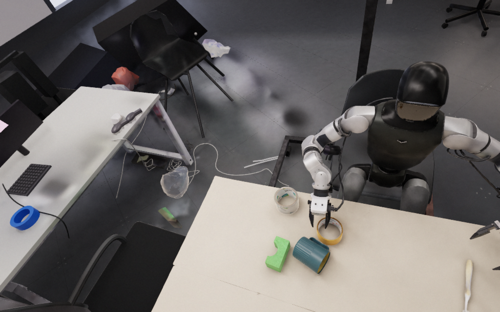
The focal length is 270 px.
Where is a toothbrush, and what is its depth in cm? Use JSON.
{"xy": [468, 285], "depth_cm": 78.6}
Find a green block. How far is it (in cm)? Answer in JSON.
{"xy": [277, 263], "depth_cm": 89.0}
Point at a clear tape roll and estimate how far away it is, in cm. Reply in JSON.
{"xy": [287, 191], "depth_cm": 106.9}
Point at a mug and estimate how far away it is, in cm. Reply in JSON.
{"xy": [320, 253], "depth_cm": 85.4}
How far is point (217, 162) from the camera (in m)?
2.328
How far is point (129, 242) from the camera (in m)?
1.432
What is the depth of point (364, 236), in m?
0.941
